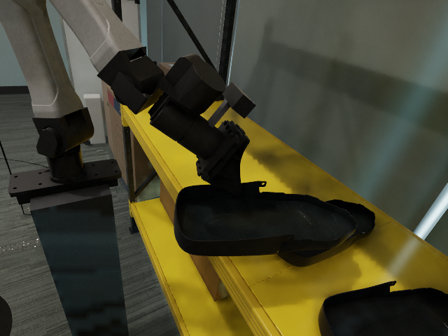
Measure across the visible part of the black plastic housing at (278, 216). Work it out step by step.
Real size ~ 32.6 cm
Edges: (173, 222), (349, 213)
Size in pixels = sqrt((349 - 173)**2 + (222 - 213)**2) = 176 px
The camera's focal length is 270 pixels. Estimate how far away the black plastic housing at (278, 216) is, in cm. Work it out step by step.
Distance from the camera = focal length * real size / size in pixels = 270 * 32.6 / 176 = 50.0 cm
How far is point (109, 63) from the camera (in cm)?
36.8
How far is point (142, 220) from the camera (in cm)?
133.2
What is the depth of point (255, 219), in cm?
47.8
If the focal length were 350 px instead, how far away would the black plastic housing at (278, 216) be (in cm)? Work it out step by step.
Distance from the camera = focal length * real size / size in pixels = 350 * 32.6 / 176 = 64.8 cm
